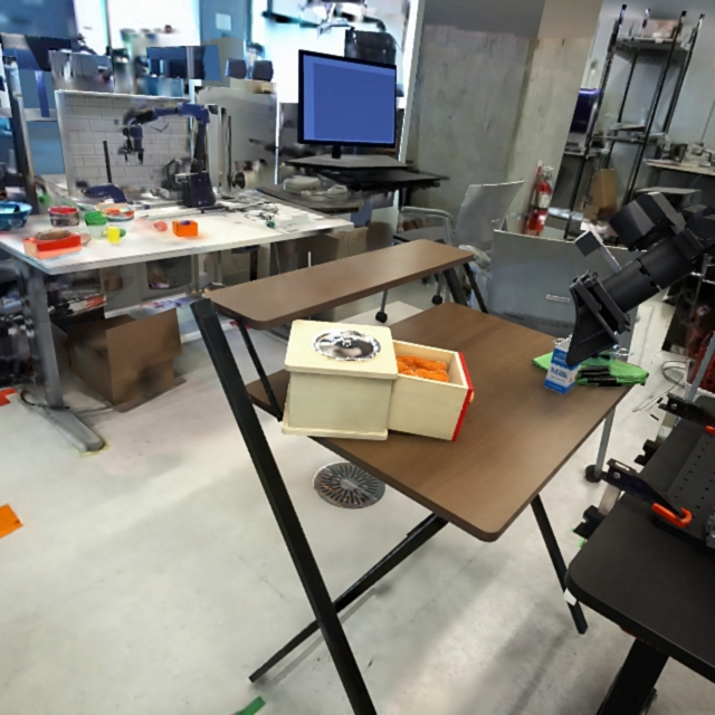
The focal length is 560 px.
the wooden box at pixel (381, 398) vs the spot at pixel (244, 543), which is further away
The spot at pixel (244, 543).
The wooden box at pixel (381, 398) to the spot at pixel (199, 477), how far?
1.16 m.
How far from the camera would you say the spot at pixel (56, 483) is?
1.66 m.
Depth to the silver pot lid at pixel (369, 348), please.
0.79 m.
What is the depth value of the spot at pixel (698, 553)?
0.63 m.
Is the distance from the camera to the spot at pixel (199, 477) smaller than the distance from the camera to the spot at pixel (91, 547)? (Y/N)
N.
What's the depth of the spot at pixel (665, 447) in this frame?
0.83 m.
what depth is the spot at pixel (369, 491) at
1.76 m.
